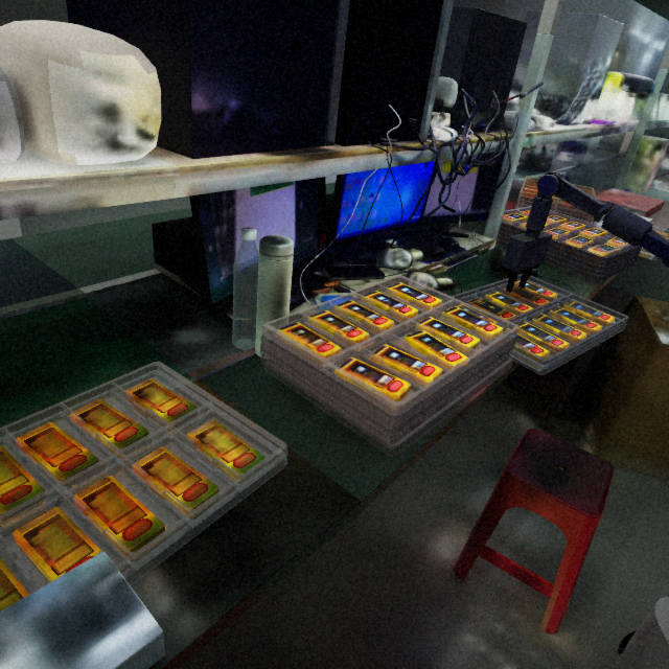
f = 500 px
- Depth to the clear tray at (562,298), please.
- Approximately 1.48 meters.
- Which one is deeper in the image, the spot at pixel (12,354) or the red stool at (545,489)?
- The red stool at (545,489) lies farther out.
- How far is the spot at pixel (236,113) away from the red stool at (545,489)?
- About 1.20 meters apart.
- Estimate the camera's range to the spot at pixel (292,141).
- The depth is 1.05 meters.
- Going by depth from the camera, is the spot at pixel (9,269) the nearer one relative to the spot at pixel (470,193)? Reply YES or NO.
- YES.
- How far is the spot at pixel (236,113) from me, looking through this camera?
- Roughly 0.91 meters from the viewpoint.
